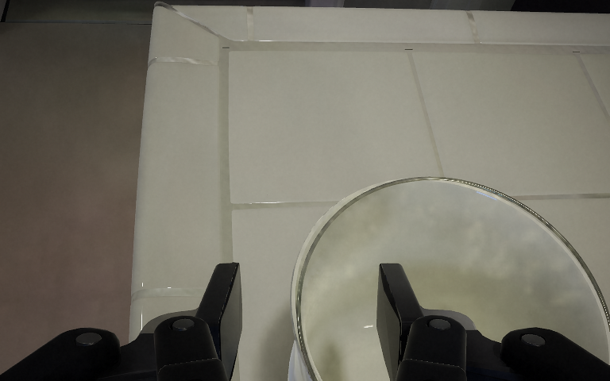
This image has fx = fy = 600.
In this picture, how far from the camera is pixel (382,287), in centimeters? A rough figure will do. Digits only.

16

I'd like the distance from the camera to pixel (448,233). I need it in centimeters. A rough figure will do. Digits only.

20

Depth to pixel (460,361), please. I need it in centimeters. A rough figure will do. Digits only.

12

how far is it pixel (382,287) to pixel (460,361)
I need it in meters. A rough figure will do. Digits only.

0.05

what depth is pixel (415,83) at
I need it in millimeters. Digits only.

355

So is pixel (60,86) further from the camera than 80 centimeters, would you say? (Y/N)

Y.

